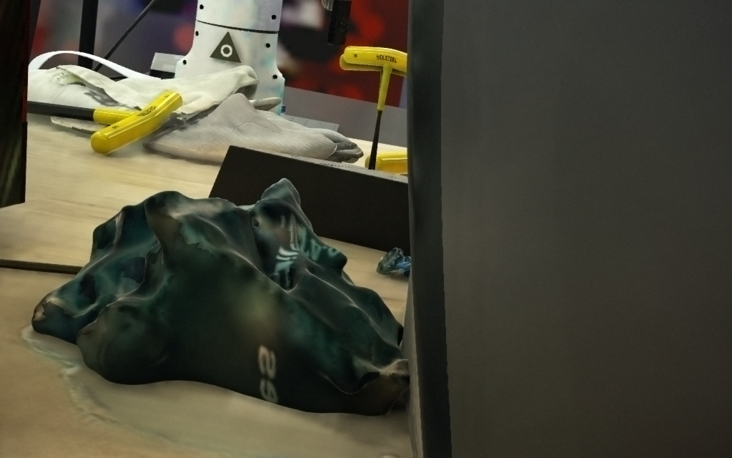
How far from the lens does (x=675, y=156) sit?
0.22 meters

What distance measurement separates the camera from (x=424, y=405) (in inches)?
10.20

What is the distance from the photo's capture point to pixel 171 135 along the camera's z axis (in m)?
0.85

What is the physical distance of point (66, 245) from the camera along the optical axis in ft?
1.87

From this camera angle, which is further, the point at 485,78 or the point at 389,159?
the point at 389,159

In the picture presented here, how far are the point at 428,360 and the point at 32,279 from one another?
1.040 feet

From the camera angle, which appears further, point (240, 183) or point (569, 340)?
point (240, 183)

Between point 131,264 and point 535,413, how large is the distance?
0.864 ft

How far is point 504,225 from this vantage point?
235 millimetres

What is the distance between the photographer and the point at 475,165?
23.5cm

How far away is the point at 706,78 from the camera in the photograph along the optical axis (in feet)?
0.71

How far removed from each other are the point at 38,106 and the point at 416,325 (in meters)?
0.70

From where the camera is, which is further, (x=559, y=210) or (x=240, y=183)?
(x=240, y=183)

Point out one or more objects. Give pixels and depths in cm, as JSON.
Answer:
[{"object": "yellow hex key", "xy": [382, 59], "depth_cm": 78.9}, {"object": "dark green bag", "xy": [150, 290], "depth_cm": 43.2}]

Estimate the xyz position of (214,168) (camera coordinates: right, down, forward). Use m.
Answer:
(-0.127, -0.051, 0.822)

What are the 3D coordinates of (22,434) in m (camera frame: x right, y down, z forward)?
(-0.125, 0.075, 0.357)

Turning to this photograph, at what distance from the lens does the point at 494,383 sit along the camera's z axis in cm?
24.4

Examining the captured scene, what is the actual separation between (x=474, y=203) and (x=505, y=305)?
2.6cm
